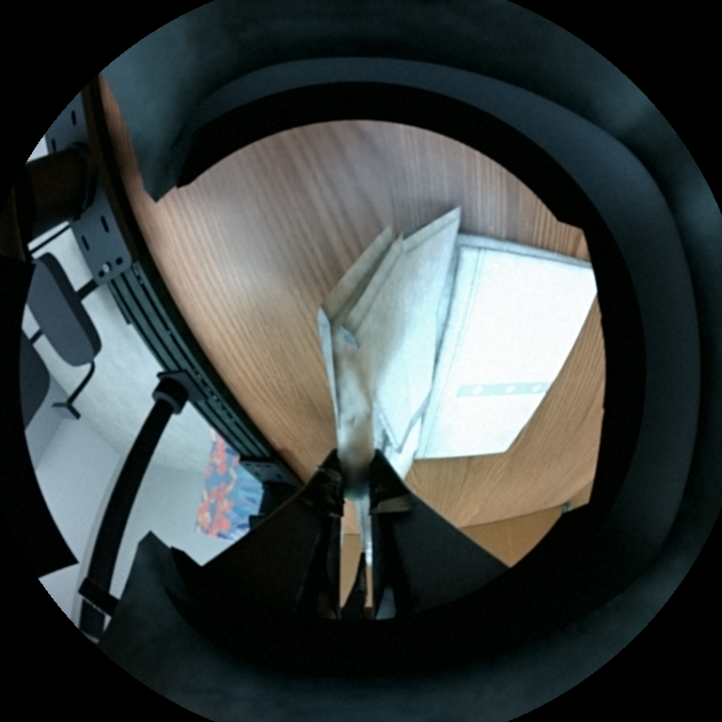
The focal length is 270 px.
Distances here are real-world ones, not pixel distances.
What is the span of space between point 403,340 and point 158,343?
23.9 cm

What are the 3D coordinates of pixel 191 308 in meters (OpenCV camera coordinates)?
(-0.157, -0.048, 0.211)

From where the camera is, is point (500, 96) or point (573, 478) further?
point (573, 478)

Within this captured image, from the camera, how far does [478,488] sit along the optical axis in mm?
463

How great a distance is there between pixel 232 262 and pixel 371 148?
0.131 m

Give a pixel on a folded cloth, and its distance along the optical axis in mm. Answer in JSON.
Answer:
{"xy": [400, 357], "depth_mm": 153}

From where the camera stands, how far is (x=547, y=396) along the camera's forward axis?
27.1cm

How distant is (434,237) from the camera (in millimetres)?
124

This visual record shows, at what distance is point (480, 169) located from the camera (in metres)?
0.130

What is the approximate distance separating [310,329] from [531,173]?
220mm

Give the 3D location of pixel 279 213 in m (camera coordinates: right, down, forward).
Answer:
(-0.055, -0.100, 0.158)

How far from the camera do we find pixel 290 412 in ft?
0.998

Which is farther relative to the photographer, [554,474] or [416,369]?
[554,474]

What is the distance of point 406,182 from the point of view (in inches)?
5.59

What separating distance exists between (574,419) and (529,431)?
8.2 centimetres

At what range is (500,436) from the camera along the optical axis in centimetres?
31.2

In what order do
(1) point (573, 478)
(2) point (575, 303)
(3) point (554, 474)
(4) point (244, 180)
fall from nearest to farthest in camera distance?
(4) point (244, 180)
(2) point (575, 303)
(3) point (554, 474)
(1) point (573, 478)

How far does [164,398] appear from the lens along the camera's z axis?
0.232 meters
